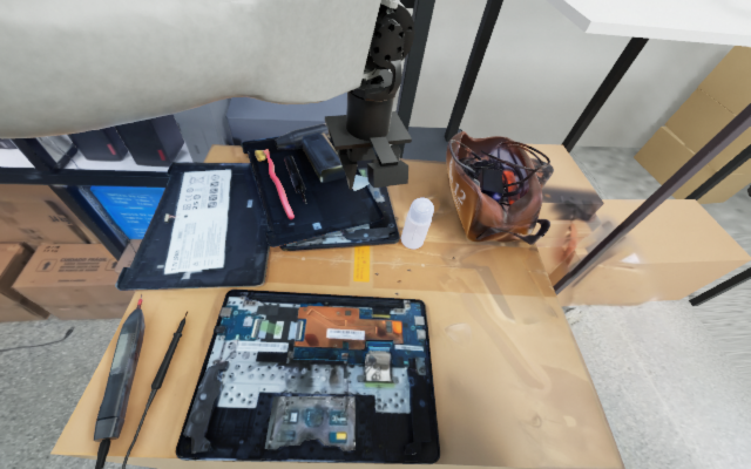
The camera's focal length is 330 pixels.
> Say the depth of the dark pen multimeter at [119, 371].
0.387 metres
> How much is the width of the open black laptop at [310, 355]?
0.205 metres
> What's the end-to-end length of the open black laptop at [310, 355]?
0.292 metres
> From this vantage point, how far off is the brown bag at [480, 215]?
0.531 metres
